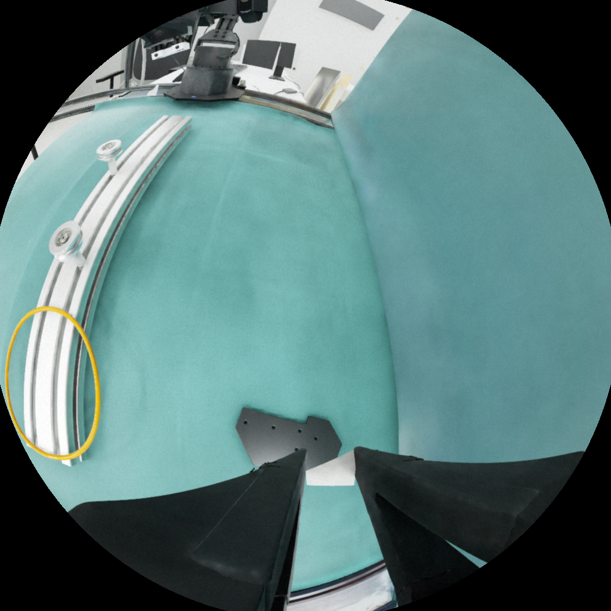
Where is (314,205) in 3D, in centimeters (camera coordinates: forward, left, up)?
(29.4, -1.3, 14.6)

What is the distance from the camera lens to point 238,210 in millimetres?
239

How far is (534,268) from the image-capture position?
0.113m

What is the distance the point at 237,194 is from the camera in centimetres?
24.8

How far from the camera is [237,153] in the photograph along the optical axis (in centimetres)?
28.5

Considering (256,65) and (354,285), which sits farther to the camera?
(256,65)

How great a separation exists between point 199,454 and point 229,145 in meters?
0.427

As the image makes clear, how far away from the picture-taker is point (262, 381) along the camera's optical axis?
0.178m

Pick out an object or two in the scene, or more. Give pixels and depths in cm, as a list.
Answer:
- silver aluminium rail (74, 263): 11.3 cm
- white trapezoid (326, 475): 6.8 cm

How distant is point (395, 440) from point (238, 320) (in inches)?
8.54

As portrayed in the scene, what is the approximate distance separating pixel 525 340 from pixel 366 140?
0.458 meters

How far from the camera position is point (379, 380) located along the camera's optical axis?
0.224 meters

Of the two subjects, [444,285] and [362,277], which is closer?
[444,285]

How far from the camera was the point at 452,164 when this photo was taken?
0.622 feet

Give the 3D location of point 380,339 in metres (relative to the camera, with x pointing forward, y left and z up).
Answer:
(0.246, -0.090, -0.041)

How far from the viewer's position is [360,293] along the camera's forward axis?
261 mm

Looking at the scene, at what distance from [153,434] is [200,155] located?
0.364 metres

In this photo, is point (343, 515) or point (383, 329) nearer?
point (343, 515)
